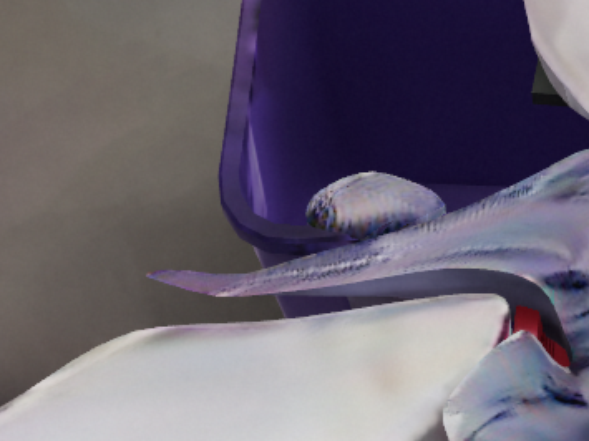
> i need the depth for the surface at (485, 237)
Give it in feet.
Roughly 12.4 feet from the viewpoint.
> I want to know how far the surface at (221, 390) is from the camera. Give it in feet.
12.5 feet, roughly.
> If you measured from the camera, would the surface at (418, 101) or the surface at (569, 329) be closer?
Going with the surface at (569, 329).
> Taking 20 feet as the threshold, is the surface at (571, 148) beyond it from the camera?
nope
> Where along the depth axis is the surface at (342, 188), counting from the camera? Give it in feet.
Maybe 12.9 feet.
